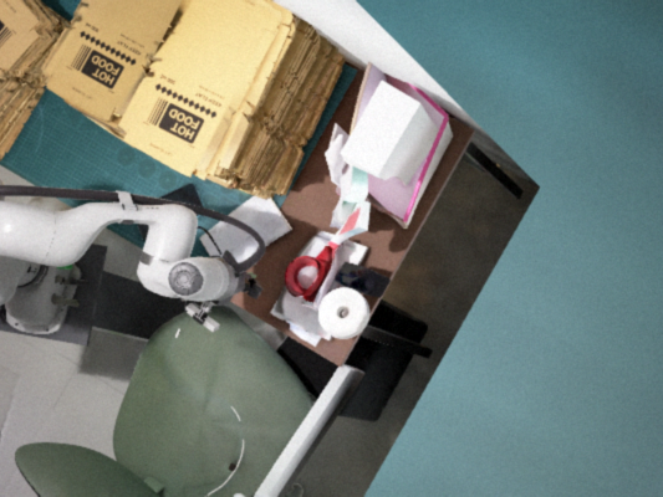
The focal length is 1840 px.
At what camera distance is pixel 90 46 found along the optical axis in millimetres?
4059

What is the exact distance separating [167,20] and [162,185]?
43.0 centimetres

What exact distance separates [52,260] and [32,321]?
64.4cm

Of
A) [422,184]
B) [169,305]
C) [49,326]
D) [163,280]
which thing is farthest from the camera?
[169,305]

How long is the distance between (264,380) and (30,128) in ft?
2.693

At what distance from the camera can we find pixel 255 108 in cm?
381.5

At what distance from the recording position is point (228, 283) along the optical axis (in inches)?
148.49

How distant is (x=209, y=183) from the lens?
422.8 centimetres

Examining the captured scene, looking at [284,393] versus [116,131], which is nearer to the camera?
[116,131]

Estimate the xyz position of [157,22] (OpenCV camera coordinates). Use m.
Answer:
(-0.381, -0.494, 4.023)

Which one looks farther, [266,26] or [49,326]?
[49,326]

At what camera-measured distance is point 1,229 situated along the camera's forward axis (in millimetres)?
3578

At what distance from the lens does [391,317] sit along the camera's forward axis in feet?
14.638

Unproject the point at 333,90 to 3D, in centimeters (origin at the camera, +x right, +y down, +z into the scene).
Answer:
(0.6, -36.1, 417.6)

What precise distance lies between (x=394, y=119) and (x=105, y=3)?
74.3cm

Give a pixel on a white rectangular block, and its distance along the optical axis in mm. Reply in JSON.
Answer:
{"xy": [396, 137], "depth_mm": 3780}

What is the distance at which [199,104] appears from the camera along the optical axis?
383.0cm

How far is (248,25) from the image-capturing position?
12.545 feet

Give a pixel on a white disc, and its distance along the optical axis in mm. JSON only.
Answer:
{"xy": [355, 317], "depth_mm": 3976}
